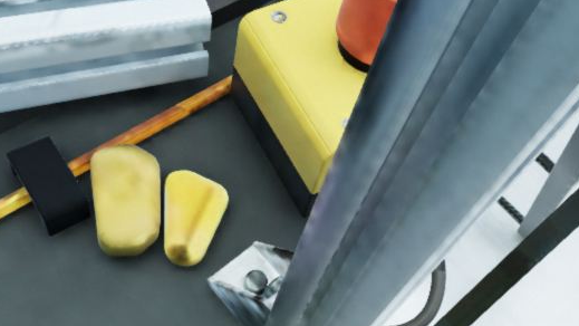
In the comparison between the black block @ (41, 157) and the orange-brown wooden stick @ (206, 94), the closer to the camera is the black block.
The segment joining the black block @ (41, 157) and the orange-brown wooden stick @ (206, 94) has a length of 8cm.
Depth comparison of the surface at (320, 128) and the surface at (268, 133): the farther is the surface at (268, 133).
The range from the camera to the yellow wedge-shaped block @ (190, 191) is 28cm.
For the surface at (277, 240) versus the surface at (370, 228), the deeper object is the surface at (277, 240).
